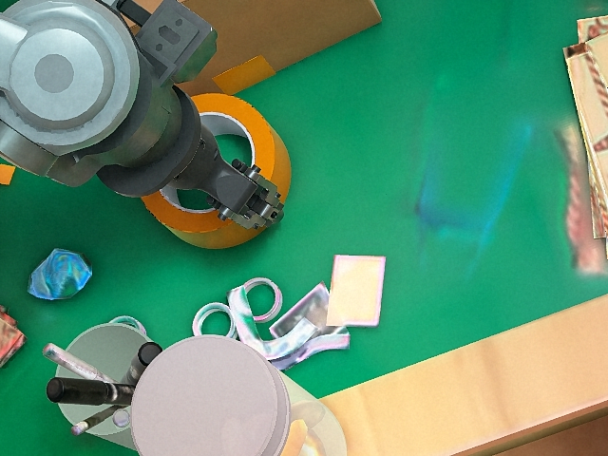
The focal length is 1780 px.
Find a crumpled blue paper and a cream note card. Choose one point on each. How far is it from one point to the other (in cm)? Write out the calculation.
Crumpled blue paper: pixel (71, 274), depth ≈ 136.5 cm
Cream note card: pixel (351, 274), depth ≈ 131.9 cm
Offset across the image ≈ 21.3 cm
Depth offset = 136.5 - 131.9 = 4.6 cm
Distance = sqrt(offset across the image^2 + depth offset^2) = sqrt(21.3^2 + 4.6^2) = 21.8 cm
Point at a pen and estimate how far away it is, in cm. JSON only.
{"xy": [85, 427], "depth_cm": 122.2}
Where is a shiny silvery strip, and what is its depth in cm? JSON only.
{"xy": [309, 313], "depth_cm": 132.0}
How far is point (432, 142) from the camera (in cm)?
133.5
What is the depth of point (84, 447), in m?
1.342
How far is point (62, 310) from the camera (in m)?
1.383
